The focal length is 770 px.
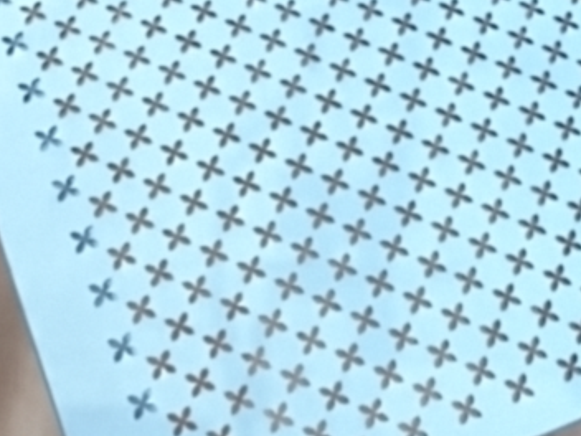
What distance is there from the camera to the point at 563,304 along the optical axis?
0.587 ft

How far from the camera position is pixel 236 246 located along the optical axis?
0.572 feet

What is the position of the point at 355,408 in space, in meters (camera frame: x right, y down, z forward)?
(0.014, 0.041, 0.165)

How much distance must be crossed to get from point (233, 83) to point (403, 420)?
0.087 meters

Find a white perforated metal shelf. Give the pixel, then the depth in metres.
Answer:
[2,55], 0.183 metres

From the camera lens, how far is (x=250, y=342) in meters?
0.167

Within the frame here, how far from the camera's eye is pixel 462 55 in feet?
0.648

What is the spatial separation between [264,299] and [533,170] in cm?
7.2

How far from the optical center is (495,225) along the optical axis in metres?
0.183

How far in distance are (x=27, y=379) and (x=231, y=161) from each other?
0.158 m

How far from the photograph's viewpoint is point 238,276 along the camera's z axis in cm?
17.2

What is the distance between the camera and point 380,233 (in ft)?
0.589

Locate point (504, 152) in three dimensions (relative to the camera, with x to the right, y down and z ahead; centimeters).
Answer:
(5.0, -1.5, 19.0)

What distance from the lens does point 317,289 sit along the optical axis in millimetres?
173

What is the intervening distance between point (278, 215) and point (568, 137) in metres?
0.073
